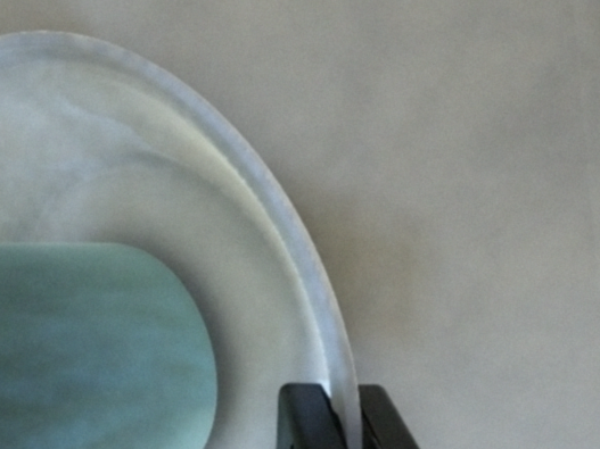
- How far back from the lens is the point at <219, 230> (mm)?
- 196 mm
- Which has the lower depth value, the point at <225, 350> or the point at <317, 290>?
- The point at <317, 290>
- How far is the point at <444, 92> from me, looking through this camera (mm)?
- 193 mm
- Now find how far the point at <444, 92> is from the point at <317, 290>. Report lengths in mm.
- 63 mm
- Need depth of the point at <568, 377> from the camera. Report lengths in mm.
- 192 mm
